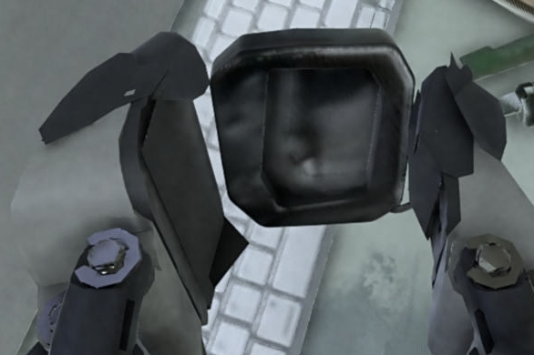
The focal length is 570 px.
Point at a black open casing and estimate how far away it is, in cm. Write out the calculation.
Location: (320, 145)
Opposite edges: (309, 28), (319, 225)
Span in pixels = sqrt((319 - 309)^2 + (225 - 28)^2) = 197 px
True span ≈ 4.6 cm
Depth = focal length * true span / span in pixels = 570 * 4.6 / 197 = 13.3 cm
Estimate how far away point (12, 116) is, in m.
0.266
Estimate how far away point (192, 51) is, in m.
0.096
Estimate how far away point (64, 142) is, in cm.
8.4
